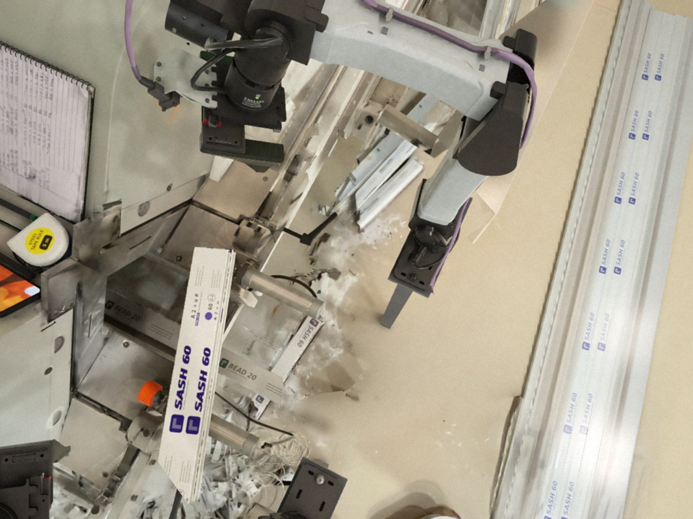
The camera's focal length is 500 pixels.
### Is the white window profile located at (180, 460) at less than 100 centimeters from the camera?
Yes.

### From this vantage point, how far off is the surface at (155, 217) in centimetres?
86

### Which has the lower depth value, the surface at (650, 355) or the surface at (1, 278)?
surface at (1, 278)

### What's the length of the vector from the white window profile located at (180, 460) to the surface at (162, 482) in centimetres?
101

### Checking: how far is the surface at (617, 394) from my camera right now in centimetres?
172

